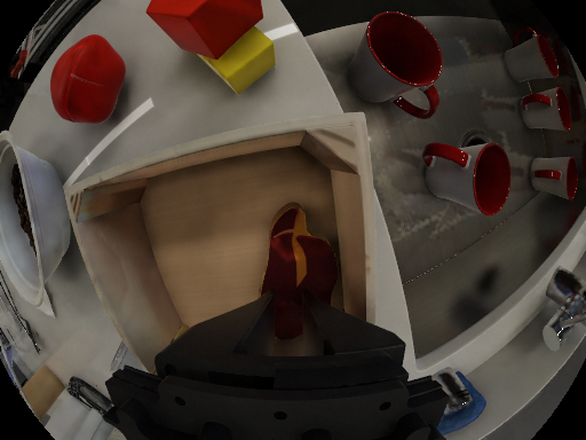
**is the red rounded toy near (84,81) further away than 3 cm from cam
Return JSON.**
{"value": true}

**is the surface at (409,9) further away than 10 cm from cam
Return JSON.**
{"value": true}

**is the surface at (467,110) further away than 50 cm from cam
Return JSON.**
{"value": false}

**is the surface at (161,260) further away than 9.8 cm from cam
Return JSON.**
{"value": true}

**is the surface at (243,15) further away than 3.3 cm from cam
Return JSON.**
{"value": true}

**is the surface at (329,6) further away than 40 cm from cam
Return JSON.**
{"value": false}

